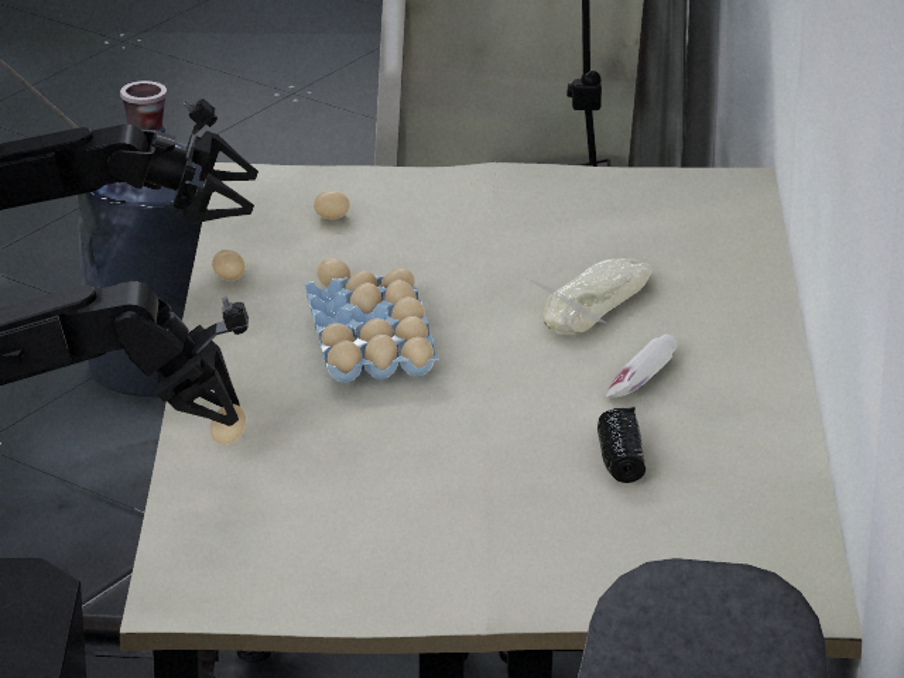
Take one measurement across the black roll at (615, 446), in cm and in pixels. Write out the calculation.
Actual size ≈ 5.0 cm
Endpoints: (601, 449), (642, 442)
Size in the image = sqrt((642 - 601)^2 + (449 - 442)^2) = 42 px
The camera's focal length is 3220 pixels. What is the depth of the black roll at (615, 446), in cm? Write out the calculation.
Depth = focal length * actual size / size in the image = 3220 * 5.0 / 42 = 383.3 cm
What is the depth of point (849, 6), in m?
3.733
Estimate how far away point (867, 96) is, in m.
3.550
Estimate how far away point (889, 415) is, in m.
3.346
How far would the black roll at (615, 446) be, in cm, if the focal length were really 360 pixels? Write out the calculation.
Depth = focal length * actual size / size in the image = 360 * 5.0 / 42 = 42.9 cm
